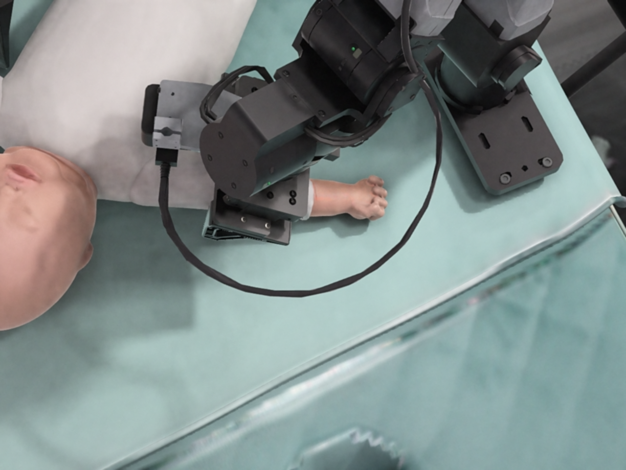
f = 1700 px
what depth is the spot at pixel (290, 397) at
Tell me briefly.
133 centimetres or so.
In this picture, how far from the camera is the spot at pixel (520, 353)? Tell me briefly.
About 136 centimetres.
depth from camera for the spot at pixel (253, 360)
Tell me briefly.
That's 134 centimetres.
What's the distance from my viewpoint to the spot at pixel (476, 459)? Tell me briefly.
It's about 133 centimetres away.
I'd like the distance from the camera to the spot at pixel (35, 118). Tell me briefly.
It's 130 centimetres away.
Could you estimate how far the spot at pixel (493, 452) is from the camera? Tell me briefly.
I'd say 133 centimetres.
What's the range from the camera to the spot at pixel (409, 281)? Tell me briefly.
The depth is 137 centimetres.
